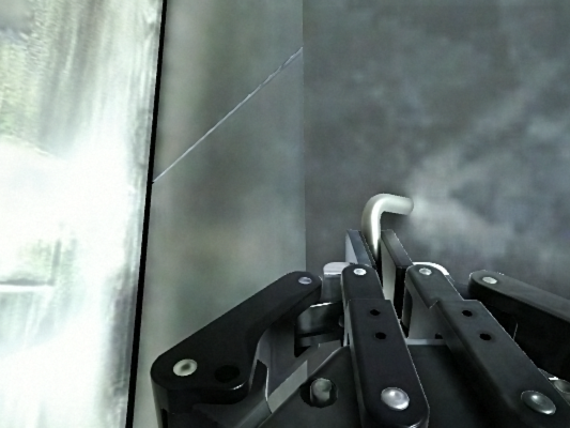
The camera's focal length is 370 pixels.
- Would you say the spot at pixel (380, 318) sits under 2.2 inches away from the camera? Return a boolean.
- False
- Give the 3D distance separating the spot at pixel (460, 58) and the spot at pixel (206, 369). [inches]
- 6.4 inches.
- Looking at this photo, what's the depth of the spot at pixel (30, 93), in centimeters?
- 70.6 centimeters.
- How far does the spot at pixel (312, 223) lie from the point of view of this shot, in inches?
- 9.3 inches.
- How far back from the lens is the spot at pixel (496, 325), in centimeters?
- 8.8 centimeters.
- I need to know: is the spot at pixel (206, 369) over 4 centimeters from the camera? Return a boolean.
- True
